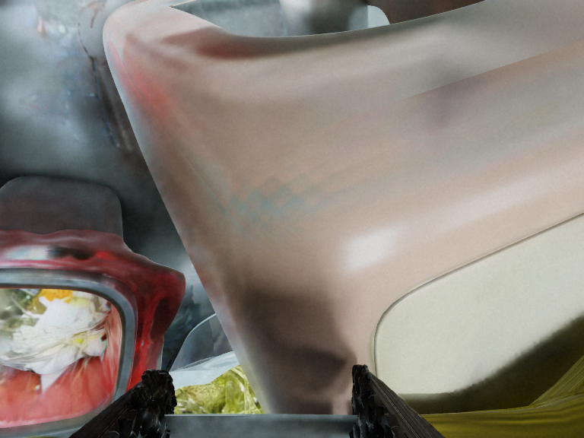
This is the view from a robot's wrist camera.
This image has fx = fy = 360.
In the real scene, the point at (461, 150) and the point at (509, 84) are separated by 30 millimetres, point to point.
The distance from the point at (427, 303) to the point at (383, 132) is 46 millimetres.
Of the point at (427, 303) and the point at (506, 44), the one nearer the lens is the point at (427, 303).
distance from the point at (506, 44) to the point at (551, 126) is roughly 42 millimetres
